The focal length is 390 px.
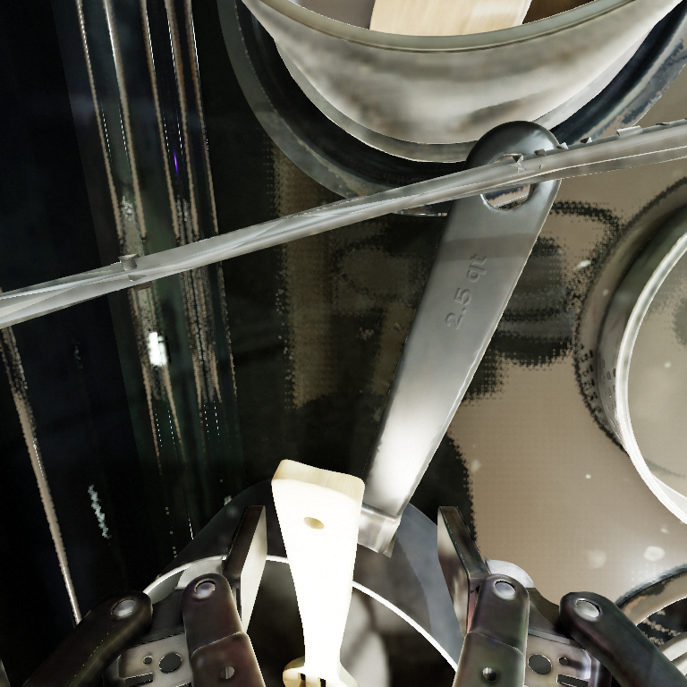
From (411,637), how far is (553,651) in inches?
8.42

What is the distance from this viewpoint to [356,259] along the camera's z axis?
0.23 metres

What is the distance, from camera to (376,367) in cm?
24.4

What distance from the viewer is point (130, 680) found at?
0.09 meters

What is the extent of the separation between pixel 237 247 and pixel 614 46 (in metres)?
0.11

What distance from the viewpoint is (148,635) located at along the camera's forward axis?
3.76 inches

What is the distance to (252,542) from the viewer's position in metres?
0.13

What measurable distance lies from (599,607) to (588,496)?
0.16m

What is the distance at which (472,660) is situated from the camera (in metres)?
0.08

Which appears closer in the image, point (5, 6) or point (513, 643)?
point (513, 643)

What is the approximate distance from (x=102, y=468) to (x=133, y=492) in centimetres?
3.5

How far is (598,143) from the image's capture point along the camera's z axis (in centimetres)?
8.2

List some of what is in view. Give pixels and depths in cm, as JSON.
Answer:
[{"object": "wooden utensil", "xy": [324, 574], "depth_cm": 14.9}]

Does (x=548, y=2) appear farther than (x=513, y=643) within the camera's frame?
Yes

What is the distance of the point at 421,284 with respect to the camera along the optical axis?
224mm

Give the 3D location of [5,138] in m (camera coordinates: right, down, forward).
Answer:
(-0.157, -0.095, 0.183)

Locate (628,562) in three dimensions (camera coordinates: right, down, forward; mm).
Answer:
(174, 133, 240)
